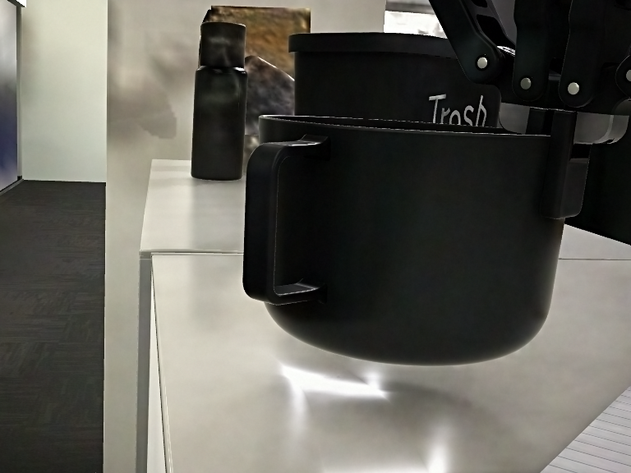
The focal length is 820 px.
As the crow flies, the spot at pixel x=324, y=139 to the black bottle at x=218, y=63 is 91.4 cm.
The estimated depth of the black bottle at x=218, y=63 from the camera is 115.8 cm.
The black cup at x=327, y=233 is at a depth of 28.7 cm.
The spot at pixel x=324, y=139 lies at roughly 27.9 cm from the camera.
In camera coordinates, the spot at pixel x=555, y=303 has a depth of 52.7 cm.
The camera is separated from the spot at pixel x=481, y=139 by 27.1 cm.
The distance separating the spot at pixel x=296, y=371 and the black cup at x=327, y=233 is roughly 9.9 cm.
For the spot at pixel x=296, y=371 versus the spot at pixel x=578, y=273, the deeper object is the spot at pixel x=578, y=273.
